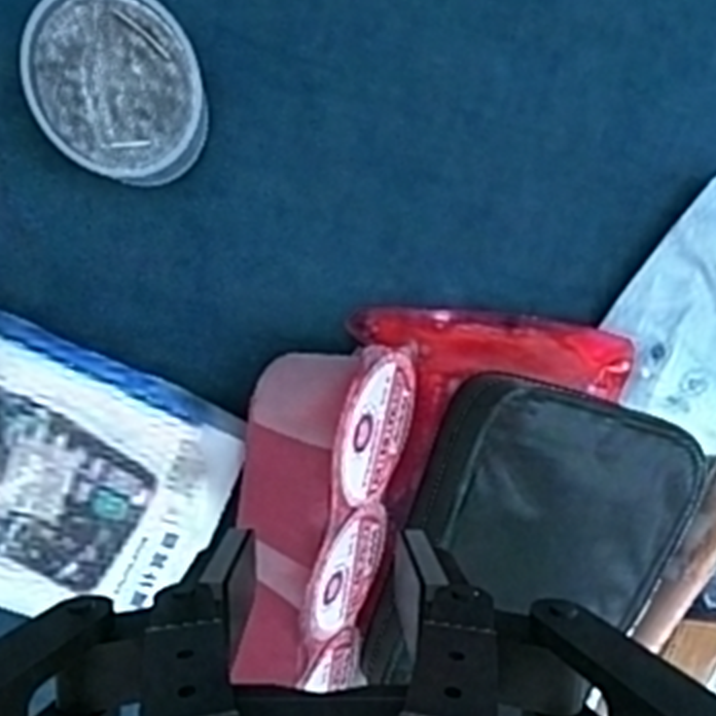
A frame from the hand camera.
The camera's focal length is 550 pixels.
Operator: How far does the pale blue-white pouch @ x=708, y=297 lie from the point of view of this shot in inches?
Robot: about 11.6 inches
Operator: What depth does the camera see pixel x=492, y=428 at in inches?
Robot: about 9.4 inches
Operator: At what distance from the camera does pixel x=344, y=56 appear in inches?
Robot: about 10.2 inches
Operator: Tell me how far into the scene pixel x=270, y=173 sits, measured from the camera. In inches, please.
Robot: about 10.3 inches
